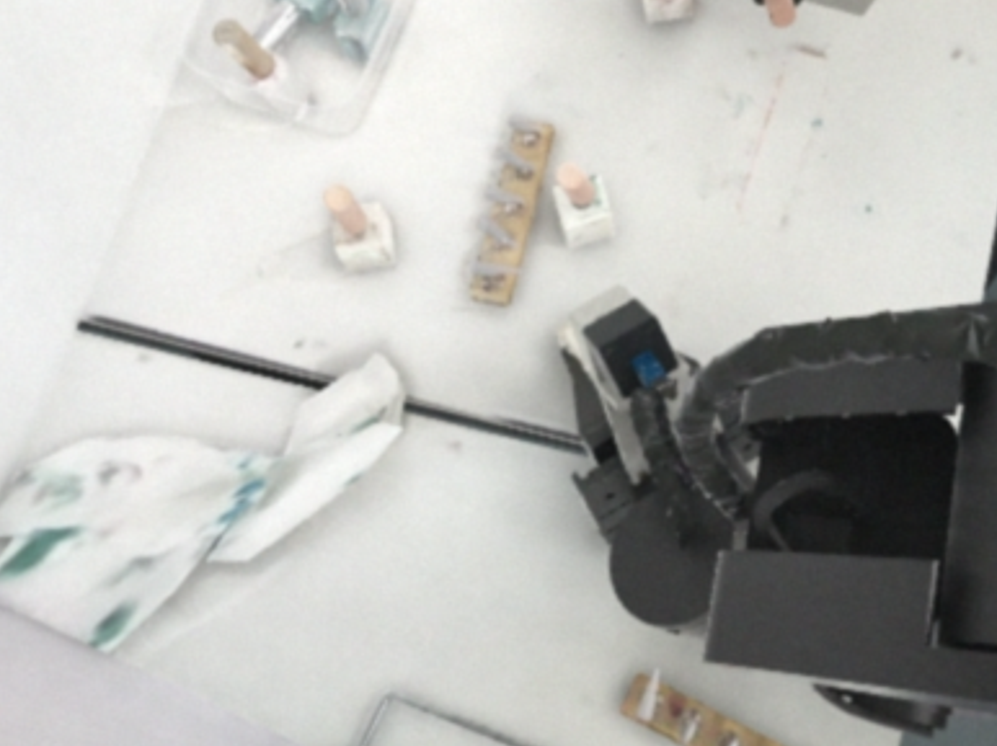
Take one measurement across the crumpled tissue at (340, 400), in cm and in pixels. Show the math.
Physical size ≈ 6.0 cm
Opposite edges: (297, 412), (405, 384)
Size in pixels = √((405 − 297)² + (412 − 384)²) = 112 px
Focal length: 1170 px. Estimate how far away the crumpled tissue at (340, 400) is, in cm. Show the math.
Distance = focal length × physical size / size in pixels = 1170 × 6.0 / 112 = 62.7 cm
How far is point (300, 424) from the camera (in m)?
0.64
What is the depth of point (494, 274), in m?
0.66
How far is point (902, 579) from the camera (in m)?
0.27
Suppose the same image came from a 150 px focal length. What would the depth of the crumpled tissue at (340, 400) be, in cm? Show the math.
Distance = focal length × physical size / size in pixels = 150 × 6.0 / 112 = 8.0 cm
